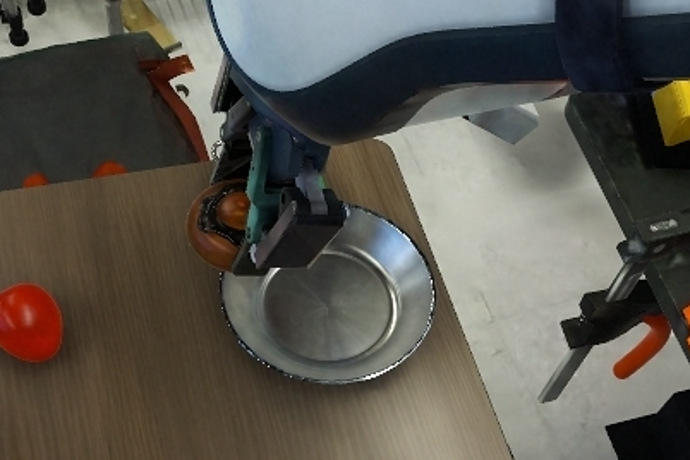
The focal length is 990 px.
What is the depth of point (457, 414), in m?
0.63
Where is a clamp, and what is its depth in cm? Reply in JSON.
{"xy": [637, 299], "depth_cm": 69.3}
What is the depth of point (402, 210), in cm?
70.0
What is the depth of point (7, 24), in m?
1.64
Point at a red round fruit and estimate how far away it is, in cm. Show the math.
Location: (26, 337)
Edges: (1, 348), (52, 297)
Apparent size = √((52 − 1)² + (348 − 297)²) = 72 px
Real size ≈ 4.1 cm
Distance from the camera = focal length × real size ÷ apparent size = 990 × 4.1 ÷ 72 = 56.4 cm
